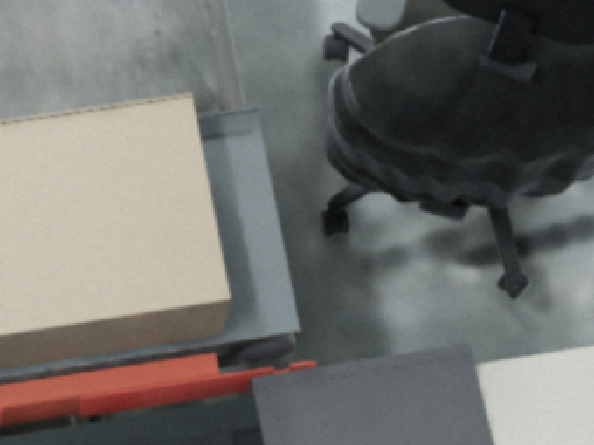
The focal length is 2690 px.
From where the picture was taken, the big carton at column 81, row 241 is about 4.24 m away.
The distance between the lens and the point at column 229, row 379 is 4.42 m.
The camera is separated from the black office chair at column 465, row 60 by 4.34 m.
